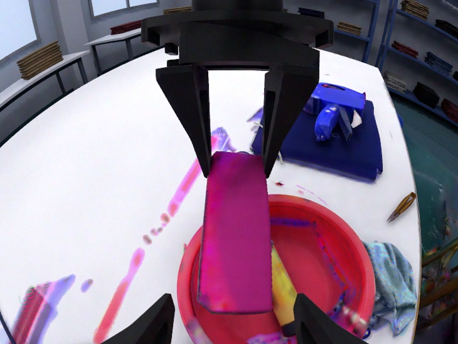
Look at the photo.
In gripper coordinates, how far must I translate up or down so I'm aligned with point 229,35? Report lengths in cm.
Up 13 cm.

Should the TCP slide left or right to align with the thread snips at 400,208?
Right.

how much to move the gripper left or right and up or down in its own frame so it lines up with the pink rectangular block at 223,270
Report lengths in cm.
Left 1 cm and up 2 cm.

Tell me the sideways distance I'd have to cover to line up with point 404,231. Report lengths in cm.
Right 26 cm.

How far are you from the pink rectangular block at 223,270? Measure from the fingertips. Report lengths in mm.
20 mm.

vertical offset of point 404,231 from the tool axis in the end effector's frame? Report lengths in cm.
Down 6 cm.

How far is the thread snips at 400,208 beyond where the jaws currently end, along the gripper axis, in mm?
159 mm.

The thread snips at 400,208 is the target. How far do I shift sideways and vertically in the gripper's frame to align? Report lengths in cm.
Right 26 cm and down 3 cm.

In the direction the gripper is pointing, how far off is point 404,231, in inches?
5 in.

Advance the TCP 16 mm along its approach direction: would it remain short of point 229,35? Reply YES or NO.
YES.

